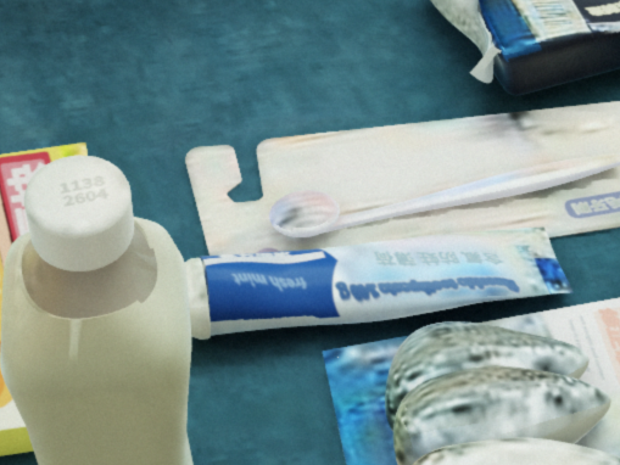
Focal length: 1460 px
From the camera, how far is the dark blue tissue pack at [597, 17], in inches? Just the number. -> 28.9
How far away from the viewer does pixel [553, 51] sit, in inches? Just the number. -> 28.5
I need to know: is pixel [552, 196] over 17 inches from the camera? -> yes
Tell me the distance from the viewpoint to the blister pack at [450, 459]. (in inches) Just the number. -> 23.4
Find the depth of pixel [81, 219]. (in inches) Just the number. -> 16.5
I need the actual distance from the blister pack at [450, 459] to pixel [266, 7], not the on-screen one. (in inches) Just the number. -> 12.0
